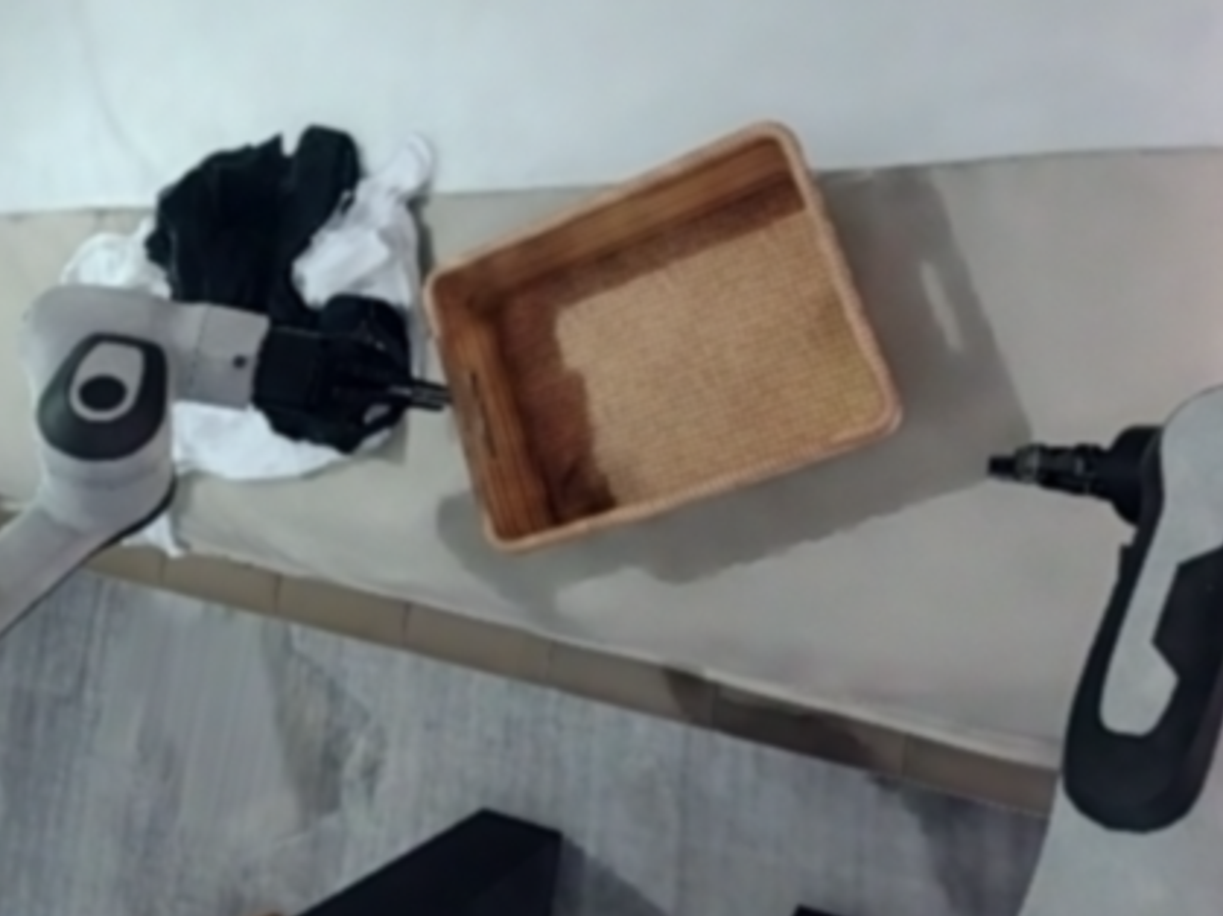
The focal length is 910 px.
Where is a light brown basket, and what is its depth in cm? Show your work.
Position in the image: (745, 371)
Opposite edges: (455, 420), (845, 269)
Span in pixels = sqrt((845 - 455)^2 + (420 - 269)^2) = 418 px
Actual span: about 39.6 cm
Distance from the camera = focal length * actual span / span in pixels = 910 * 39.6 / 418 = 86.2 cm
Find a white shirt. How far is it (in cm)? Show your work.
Position in the image: (372, 220)
Opposite edges: (303, 251), (417, 253)
Span in pixels = sqrt((417 - 303)^2 + (253 - 251)^2) = 114 px
Actual span: about 13.5 cm
Distance from the camera = focal length * actual span / span in pixels = 910 * 13.5 / 114 = 107.8 cm
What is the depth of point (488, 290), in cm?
98.2
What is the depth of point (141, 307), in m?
0.762
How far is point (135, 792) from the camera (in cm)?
166.2
